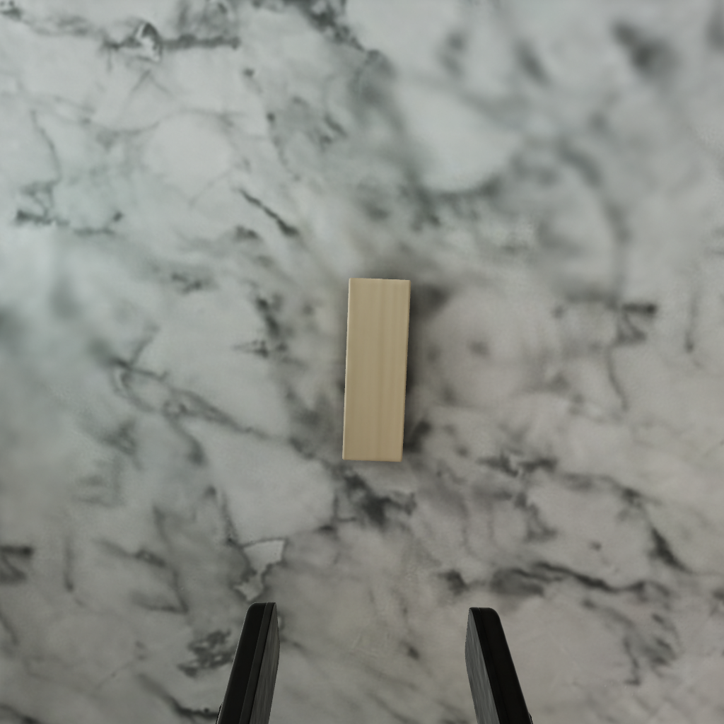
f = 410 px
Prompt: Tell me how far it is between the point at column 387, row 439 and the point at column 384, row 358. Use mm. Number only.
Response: 33

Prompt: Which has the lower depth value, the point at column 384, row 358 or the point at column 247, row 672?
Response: point at column 247, row 672

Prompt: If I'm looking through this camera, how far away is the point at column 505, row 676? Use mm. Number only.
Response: 83

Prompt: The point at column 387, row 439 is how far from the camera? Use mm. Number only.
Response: 168

